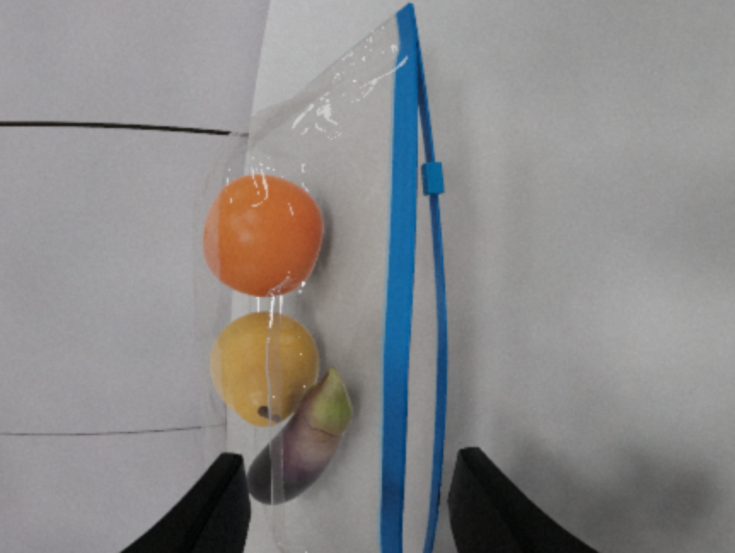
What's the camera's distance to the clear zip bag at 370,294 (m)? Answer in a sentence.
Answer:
Its depth is about 0.136 metres.
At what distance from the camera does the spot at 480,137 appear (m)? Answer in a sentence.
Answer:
I'd say 0.159 metres.
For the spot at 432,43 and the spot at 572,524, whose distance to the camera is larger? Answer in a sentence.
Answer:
It would be the spot at 432,43.
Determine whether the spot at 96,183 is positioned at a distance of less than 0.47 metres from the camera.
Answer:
Yep.
